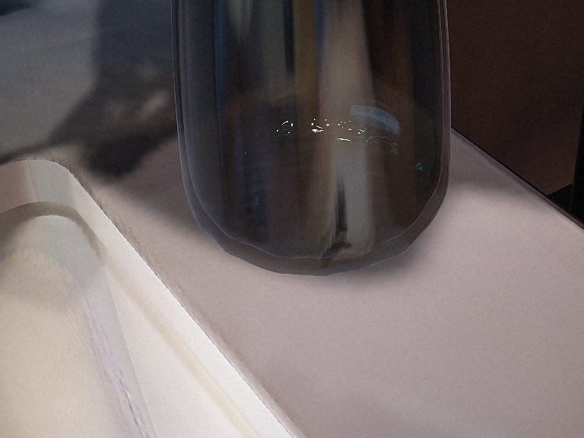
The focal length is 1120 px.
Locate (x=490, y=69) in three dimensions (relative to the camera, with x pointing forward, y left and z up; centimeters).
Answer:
(116.7, -20.6, 15.6)

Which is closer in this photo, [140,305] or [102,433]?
[140,305]

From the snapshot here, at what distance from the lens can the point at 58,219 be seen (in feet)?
1.286

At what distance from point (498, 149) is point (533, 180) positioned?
0.092 m

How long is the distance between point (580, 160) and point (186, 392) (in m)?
0.420

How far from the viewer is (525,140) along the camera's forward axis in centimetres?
126.4

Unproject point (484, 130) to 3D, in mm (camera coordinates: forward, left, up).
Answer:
(1215, -209, 96)

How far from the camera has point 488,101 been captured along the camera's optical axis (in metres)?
1.193

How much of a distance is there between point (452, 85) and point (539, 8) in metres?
0.122

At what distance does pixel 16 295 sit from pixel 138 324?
0.053 m

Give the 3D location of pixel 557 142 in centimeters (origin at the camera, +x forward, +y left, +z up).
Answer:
(129.9, -30.8, 8.9)

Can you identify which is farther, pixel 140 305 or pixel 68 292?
pixel 68 292

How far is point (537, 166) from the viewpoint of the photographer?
4.273 feet

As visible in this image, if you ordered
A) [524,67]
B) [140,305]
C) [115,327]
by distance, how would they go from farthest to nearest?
[524,67]
[115,327]
[140,305]

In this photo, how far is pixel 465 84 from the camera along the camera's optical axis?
115.8 centimetres

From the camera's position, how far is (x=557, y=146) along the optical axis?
1.303 m

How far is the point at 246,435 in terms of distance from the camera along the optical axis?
31.7 cm

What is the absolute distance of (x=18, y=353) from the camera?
39.3 centimetres

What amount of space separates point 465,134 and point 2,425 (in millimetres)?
878

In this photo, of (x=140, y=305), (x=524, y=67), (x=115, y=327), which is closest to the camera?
(x=140, y=305)

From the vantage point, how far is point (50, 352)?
395mm

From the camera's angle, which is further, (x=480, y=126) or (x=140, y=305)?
(x=480, y=126)

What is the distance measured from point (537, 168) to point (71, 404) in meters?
0.990
